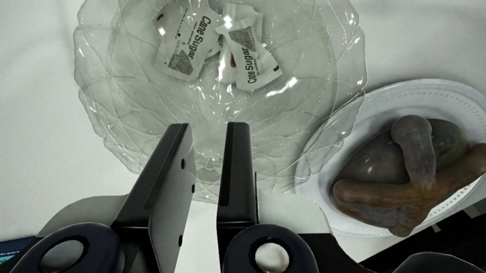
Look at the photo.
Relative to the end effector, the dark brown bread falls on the right.
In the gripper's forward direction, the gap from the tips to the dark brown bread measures 3 inches.
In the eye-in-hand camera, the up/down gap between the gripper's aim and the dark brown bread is 3 inches down.
